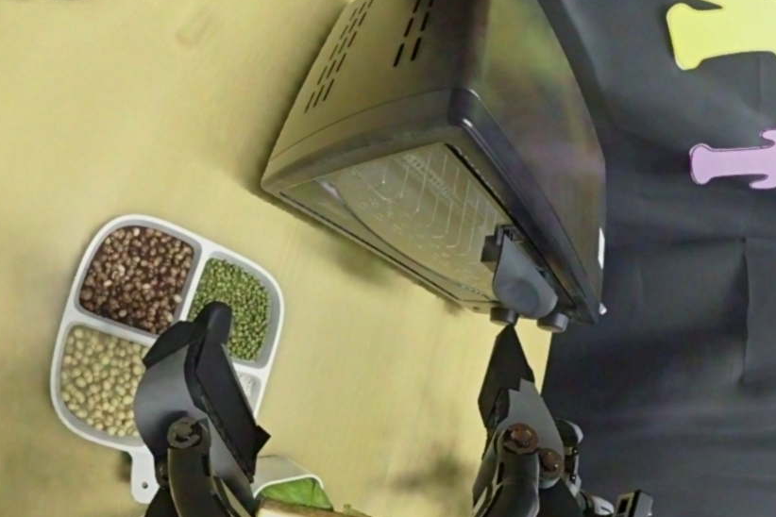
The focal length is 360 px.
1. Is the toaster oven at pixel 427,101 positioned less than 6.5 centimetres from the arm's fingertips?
no
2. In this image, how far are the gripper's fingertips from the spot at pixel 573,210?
22.7 centimetres
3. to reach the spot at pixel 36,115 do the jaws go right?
no
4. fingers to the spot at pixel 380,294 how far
26.2 centimetres
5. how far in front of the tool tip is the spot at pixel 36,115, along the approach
10.6 centimetres
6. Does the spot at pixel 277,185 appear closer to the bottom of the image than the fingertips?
no
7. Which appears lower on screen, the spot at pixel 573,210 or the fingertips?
the fingertips
